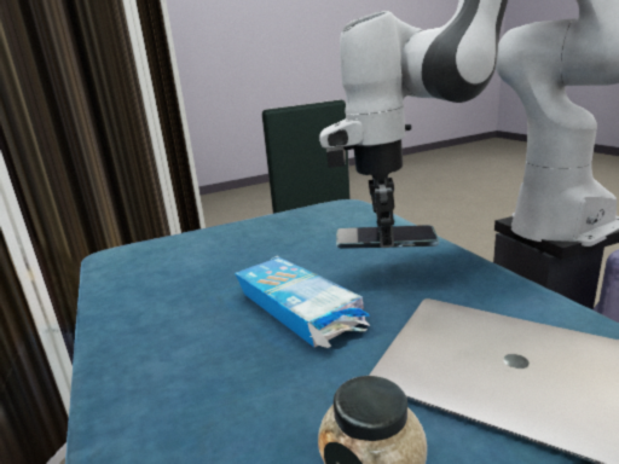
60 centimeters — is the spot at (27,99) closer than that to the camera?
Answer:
Nope
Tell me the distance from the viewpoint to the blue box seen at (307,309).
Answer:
64.4 centimeters
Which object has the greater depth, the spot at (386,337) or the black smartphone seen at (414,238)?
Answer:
The black smartphone seen at (414,238)
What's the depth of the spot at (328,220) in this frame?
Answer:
110.7 centimeters
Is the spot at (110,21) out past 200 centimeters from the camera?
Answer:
Nope
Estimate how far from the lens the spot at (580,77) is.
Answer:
76.1 centimeters
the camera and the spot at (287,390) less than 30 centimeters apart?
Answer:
Nope
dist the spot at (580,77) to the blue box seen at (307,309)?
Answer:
60.1 centimeters
